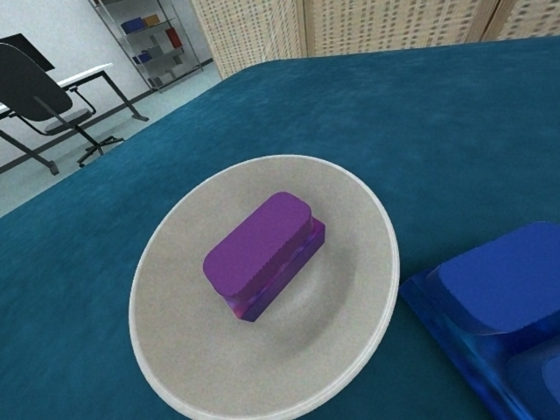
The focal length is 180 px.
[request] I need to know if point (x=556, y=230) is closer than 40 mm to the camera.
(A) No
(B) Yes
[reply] (A) No
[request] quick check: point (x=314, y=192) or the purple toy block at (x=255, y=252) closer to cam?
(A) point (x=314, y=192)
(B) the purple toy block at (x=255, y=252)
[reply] (B) the purple toy block at (x=255, y=252)
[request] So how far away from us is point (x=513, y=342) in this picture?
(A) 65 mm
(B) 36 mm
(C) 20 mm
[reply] (A) 65 mm
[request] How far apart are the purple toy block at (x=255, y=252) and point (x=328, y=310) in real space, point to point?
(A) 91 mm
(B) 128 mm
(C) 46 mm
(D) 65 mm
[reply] (C) 46 mm
